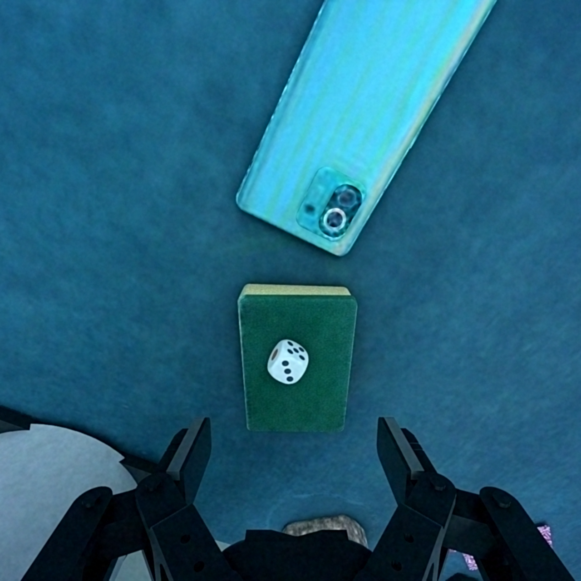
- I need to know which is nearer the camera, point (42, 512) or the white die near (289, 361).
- That's the white die near (289, 361).
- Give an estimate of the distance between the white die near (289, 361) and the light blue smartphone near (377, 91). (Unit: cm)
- Approximately 14 cm.
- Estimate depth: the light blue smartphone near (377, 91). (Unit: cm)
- The depth is 14 cm.
